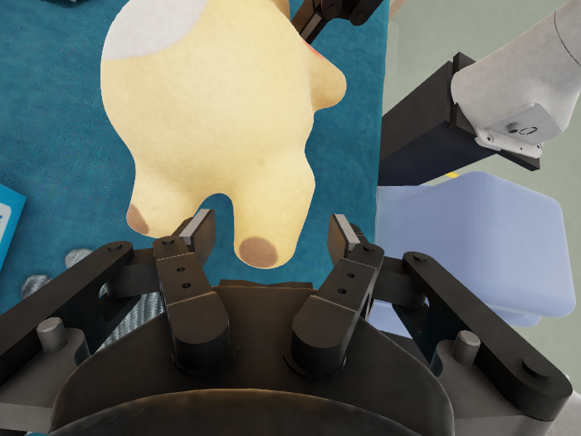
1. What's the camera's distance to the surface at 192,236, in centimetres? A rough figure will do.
approx. 12 cm
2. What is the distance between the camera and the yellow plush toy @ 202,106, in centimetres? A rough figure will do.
approx. 11 cm
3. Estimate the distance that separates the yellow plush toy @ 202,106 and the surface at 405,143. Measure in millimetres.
approx. 530 mm
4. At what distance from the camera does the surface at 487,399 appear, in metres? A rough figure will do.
approx. 0.06 m
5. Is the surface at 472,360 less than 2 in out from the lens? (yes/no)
no
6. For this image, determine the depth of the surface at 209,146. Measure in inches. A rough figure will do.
approx. 5 in
